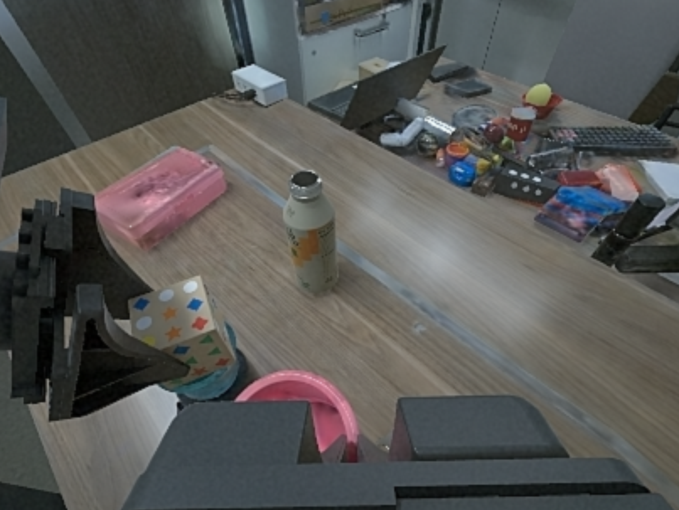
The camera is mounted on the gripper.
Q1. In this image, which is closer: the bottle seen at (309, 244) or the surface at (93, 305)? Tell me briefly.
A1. Pretty sure it's the surface at (93, 305).

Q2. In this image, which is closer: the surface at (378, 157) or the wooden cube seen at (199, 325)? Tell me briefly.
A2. Pretty sure it's the wooden cube seen at (199, 325).

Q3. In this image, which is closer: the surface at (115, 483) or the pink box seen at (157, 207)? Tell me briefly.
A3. Pretty sure it's the surface at (115, 483).

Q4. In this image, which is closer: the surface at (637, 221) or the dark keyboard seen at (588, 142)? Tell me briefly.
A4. Pretty sure it's the surface at (637, 221).

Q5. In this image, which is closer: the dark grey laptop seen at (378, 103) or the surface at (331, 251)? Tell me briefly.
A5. Pretty sure it's the surface at (331, 251).

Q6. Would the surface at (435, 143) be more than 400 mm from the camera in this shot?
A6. Yes

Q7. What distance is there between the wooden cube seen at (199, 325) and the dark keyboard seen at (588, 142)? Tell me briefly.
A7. ~1114 mm

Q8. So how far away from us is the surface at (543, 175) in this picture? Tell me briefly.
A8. I'd estimate 837 mm.

